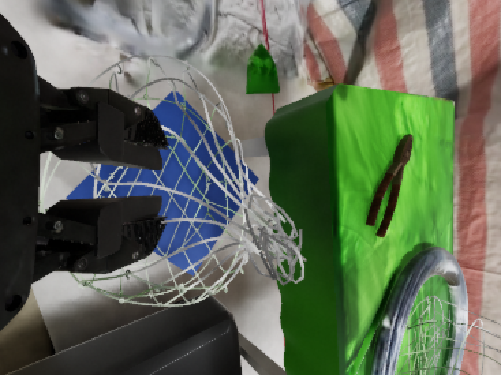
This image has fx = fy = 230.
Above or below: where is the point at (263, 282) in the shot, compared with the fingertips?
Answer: Below
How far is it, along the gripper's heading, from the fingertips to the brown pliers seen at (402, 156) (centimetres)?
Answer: 22.5 cm
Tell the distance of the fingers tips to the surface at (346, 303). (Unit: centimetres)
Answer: 31.2 cm
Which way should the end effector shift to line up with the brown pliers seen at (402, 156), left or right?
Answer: Right
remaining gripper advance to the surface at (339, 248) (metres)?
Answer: 0.146 m
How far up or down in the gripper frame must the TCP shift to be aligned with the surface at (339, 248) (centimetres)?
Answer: Down: 8.9 cm
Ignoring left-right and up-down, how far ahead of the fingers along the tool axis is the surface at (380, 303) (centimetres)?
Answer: 22.7 cm
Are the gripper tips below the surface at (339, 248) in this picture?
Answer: No
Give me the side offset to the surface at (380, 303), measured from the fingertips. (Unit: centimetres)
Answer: Right: 28.1 cm
